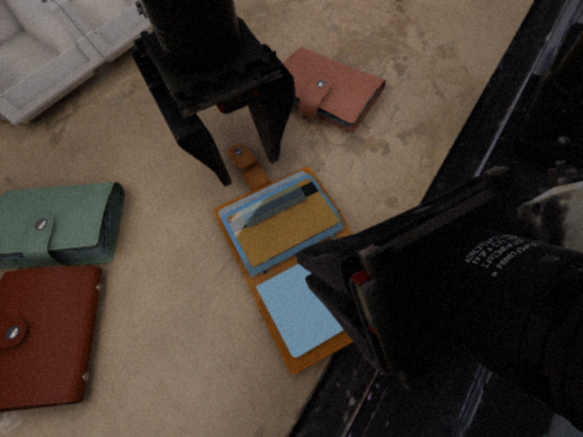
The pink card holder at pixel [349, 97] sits 0.381 m from the camera.
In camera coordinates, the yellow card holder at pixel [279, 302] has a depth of 0.299 m.
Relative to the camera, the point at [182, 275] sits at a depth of 0.320 m.
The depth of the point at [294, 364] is 0.278 m.
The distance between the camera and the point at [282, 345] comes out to 0.285 m.
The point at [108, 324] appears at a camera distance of 0.303 m.
